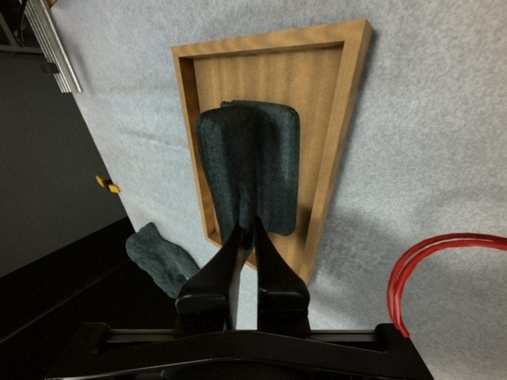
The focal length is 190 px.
the crumpled dark green towel at pixel (168, 254) z distance from camera:
46 centimeters
TCP correction for the crumpled dark green towel at pixel (168, 254):
left 20 centimeters; down 27 centimeters
the wooden tray wall at pixel (339, 132) depth:
12 centimeters
left/right shift for the wooden tray wall at pixel (339, 132):
right 6 centimeters
